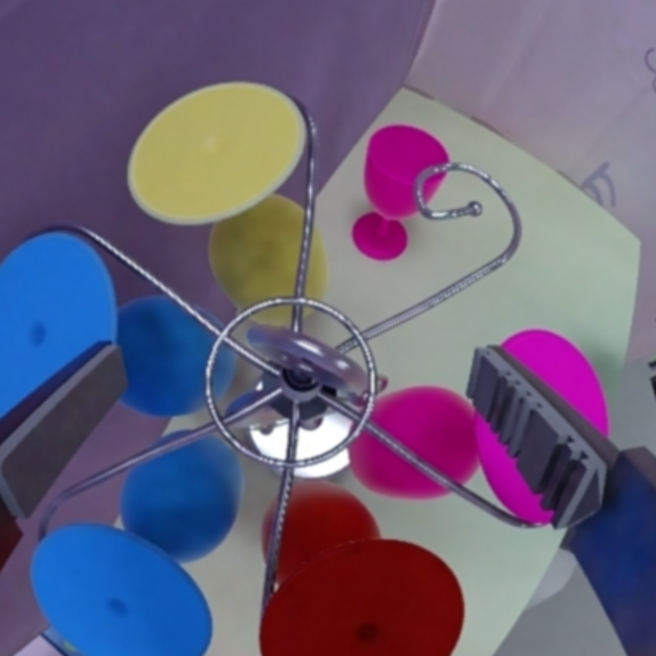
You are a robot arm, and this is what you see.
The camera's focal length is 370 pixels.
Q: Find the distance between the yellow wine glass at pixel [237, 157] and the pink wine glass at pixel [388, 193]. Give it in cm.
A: about 24.0 cm
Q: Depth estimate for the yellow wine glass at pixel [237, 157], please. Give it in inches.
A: about 5.2 in
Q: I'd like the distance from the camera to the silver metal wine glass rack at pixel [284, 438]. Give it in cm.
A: about 39.6 cm
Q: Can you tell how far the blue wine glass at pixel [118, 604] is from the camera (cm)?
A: about 9.6 cm
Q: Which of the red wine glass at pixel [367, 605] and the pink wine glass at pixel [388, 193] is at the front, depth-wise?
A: the red wine glass
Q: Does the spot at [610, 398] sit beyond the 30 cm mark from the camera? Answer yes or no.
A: yes
